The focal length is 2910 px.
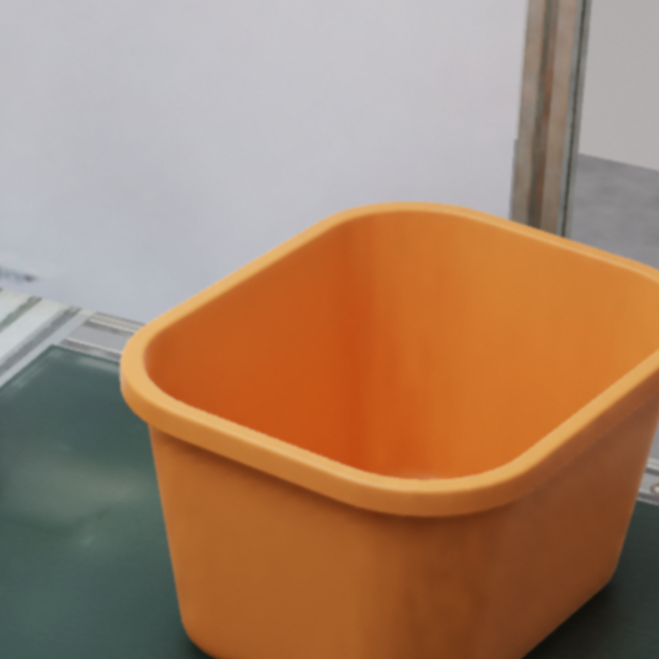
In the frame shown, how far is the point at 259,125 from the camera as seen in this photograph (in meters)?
1.80

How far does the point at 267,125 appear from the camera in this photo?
1.80m

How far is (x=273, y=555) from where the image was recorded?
1.48m

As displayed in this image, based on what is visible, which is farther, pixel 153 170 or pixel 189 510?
pixel 153 170

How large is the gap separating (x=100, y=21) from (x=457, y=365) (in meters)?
0.33

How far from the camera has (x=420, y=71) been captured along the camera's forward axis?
1.74 meters

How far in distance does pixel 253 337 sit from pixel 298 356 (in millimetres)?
48

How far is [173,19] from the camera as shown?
1.79m

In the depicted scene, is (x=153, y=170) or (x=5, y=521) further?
(x=153, y=170)

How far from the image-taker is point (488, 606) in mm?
1482

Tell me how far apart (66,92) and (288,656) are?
486 mm

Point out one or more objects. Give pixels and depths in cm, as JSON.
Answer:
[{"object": "orange tub", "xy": [366, 534], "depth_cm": 143.3}]

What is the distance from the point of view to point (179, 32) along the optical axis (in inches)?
70.77

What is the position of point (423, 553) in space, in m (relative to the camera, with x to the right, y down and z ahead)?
(0.046, 0.111, 1.434)

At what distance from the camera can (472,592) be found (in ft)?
4.80

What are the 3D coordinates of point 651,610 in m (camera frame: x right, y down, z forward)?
(0.180, 0.158, 1.625)

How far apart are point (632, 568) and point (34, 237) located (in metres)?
0.48

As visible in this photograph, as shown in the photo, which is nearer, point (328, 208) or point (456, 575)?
point (456, 575)
